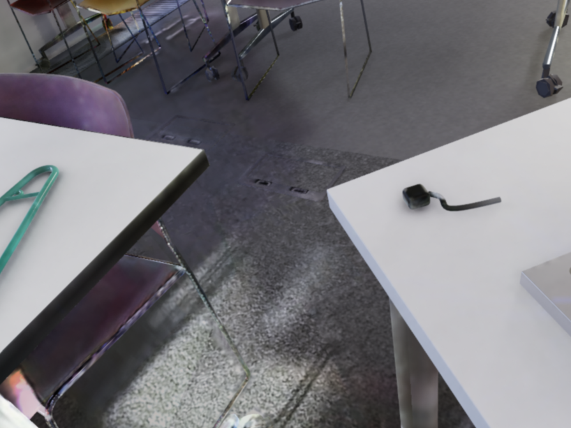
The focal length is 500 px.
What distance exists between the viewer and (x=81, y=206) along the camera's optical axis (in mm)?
585

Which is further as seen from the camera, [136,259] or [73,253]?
[136,259]

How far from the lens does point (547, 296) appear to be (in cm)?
34.6

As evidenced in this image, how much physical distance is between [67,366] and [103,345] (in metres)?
0.061

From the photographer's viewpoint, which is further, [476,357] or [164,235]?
[164,235]

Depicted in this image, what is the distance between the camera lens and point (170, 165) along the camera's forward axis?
61.3 cm

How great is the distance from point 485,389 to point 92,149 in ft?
1.864

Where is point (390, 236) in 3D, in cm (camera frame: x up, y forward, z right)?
(-1.9, 43.7, 9.0)

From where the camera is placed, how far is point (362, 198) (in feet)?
1.577

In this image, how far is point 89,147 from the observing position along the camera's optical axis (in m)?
0.689

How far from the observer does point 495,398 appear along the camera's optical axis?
315 millimetres

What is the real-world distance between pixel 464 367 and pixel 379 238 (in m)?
0.135

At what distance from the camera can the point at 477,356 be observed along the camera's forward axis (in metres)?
0.339

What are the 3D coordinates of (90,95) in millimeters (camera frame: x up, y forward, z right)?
(200, 850, -330)

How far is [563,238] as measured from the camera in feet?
1.307

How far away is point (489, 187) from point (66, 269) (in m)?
0.414

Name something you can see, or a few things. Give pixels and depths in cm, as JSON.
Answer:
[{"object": "green coat hanger", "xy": [46, 189], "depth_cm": 61.4}]

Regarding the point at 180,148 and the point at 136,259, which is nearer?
the point at 180,148
